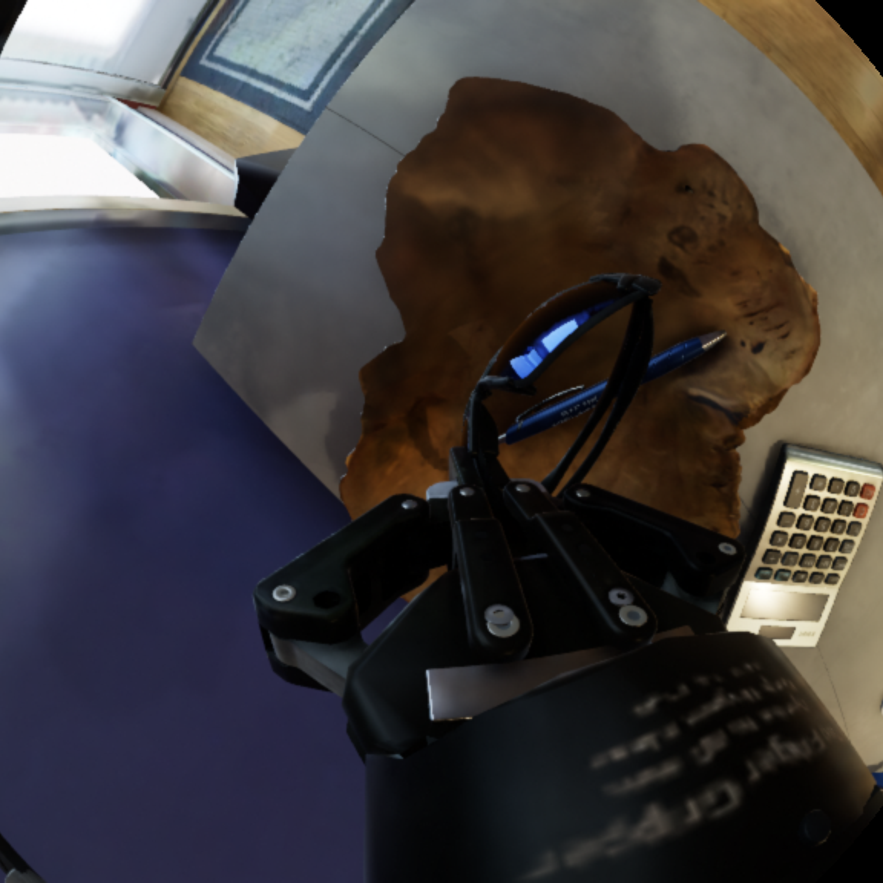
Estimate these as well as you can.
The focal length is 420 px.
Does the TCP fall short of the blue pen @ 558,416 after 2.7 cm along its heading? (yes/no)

yes

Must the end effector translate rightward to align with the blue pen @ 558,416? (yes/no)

yes

